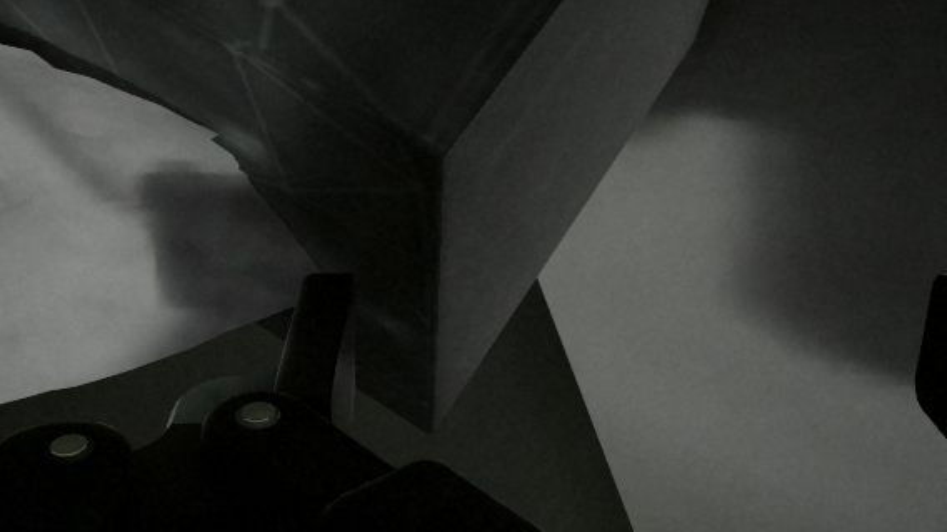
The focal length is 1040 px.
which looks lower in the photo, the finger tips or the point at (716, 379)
the point at (716, 379)
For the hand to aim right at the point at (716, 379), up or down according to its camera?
down
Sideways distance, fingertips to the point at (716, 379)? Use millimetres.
83 mm right
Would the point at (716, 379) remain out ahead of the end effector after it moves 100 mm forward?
yes
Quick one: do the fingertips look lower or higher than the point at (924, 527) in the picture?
higher
